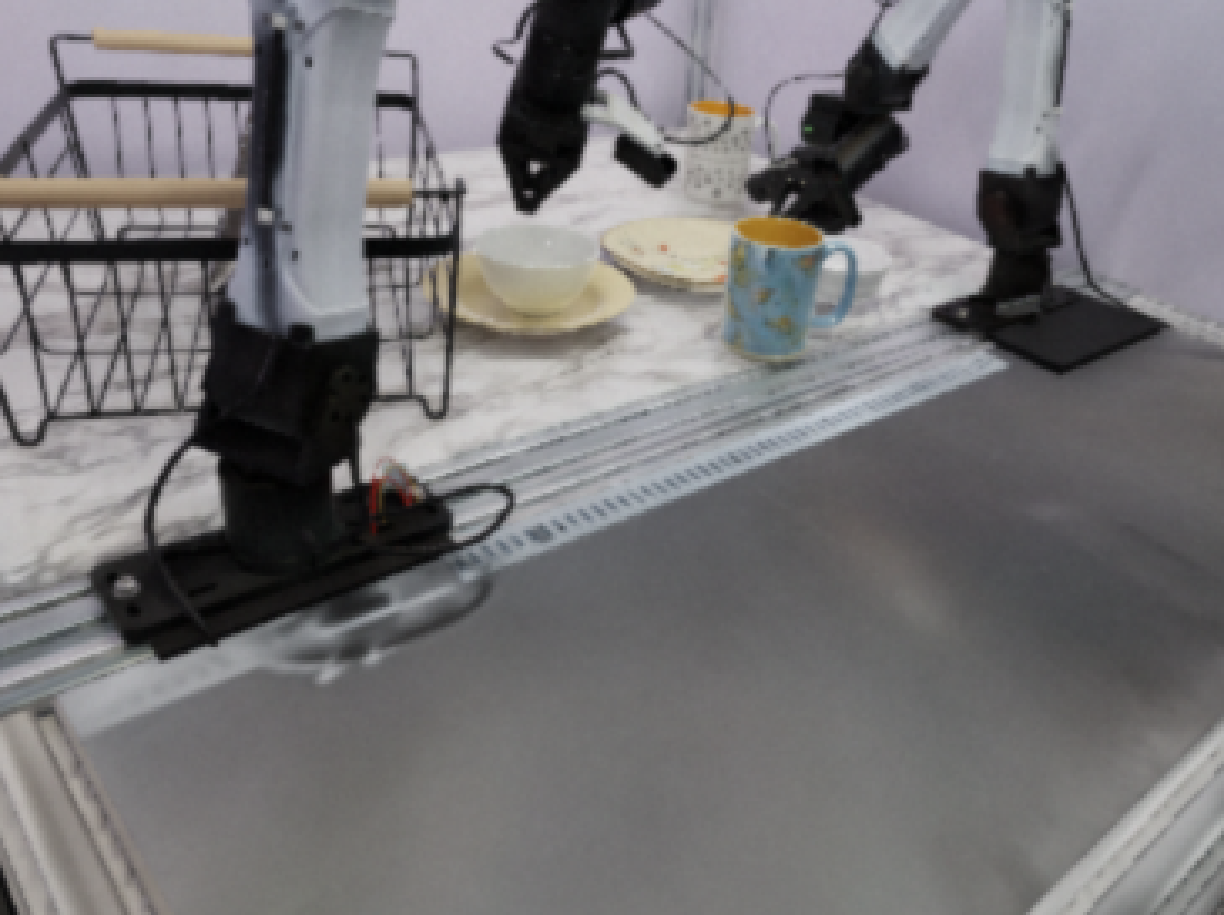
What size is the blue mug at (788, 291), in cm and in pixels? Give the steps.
Real size: about 13.5 cm
Edge pixels: (781, 361), (797, 221)
Size in the image = sqrt((797 - 781)^2 + (361 - 221)^2) = 141 px
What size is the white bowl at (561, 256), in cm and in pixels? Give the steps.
Real size: about 9.9 cm
Edge pixels: (482, 271), (593, 271)
Size in the image = 593 - 482 = 111 px
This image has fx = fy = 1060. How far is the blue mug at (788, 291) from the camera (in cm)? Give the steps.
Distance = focal length * real size / size in the image = 1060 * 13.5 / 141 = 101.5 cm
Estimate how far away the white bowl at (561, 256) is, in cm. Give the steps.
Distance = focal length * real size / size in the image = 1060 * 9.9 / 111 = 94.5 cm
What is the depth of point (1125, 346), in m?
1.131
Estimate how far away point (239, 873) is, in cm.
47.2
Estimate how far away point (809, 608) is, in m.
0.683
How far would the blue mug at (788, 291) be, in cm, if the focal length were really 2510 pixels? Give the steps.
Distance = focal length * real size / size in the image = 2510 * 13.5 / 141 = 240.3 cm
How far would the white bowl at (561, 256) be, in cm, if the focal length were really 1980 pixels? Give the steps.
Distance = focal length * real size / size in the image = 1980 * 9.9 / 111 = 176.6 cm
